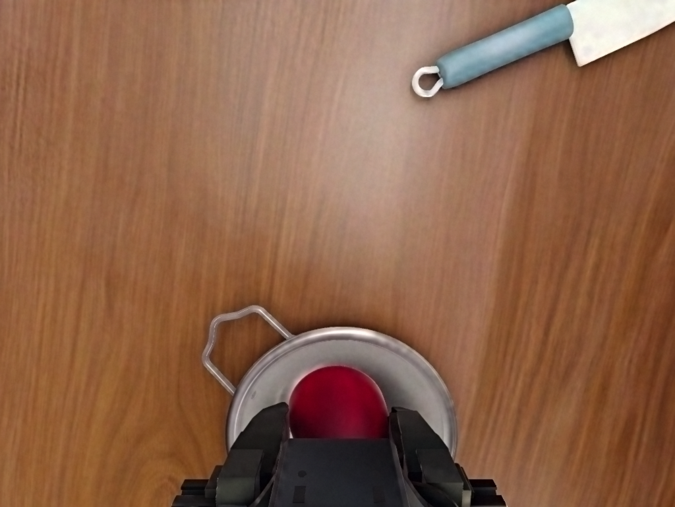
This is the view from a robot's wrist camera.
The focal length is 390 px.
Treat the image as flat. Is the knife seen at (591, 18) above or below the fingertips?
In the image, the knife seen at (591, 18) is above the fingertips.
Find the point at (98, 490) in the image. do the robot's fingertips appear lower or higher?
In the image, the robot's fingertips appear higher than the point at (98, 490).
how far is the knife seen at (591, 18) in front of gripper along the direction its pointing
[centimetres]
The approach depth from the fingertips to the knife is about 2.9 cm.
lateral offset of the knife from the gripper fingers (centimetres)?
The TCP must translate sideways to align with the knife, by 10.8 cm right.
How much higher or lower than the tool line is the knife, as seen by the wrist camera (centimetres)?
In the wrist view, the vertical jog that puts the tool tip in line with the knife is 17.0 cm up.
